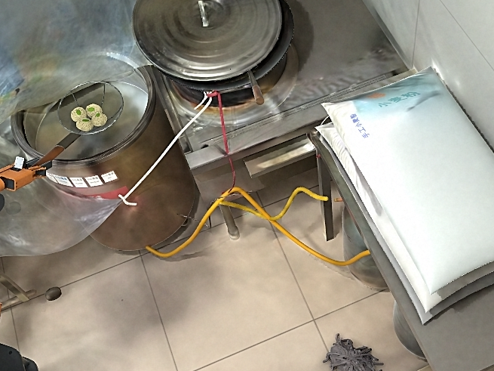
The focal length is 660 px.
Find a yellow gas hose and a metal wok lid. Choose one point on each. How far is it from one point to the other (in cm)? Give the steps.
Yellow gas hose: at (247, 194), depth ≈ 250.6 cm
Metal wok lid: at (225, 25), depth ≈ 229.4 cm
Difference across the image ≈ 59.2 cm
Depth difference = 250.6 - 229.4 = 21.2 cm
Total distance = sqrt(difference across the image^2 + depth difference^2) = sqrt(59.2^2 + 21.2^2) = 62.9 cm
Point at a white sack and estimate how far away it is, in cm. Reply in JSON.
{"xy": [449, 229], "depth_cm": 182.8}
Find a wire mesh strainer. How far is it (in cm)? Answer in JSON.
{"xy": [106, 94], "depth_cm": 237.2}
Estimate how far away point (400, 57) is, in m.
2.50
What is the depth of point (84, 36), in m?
2.48
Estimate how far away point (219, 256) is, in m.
2.95
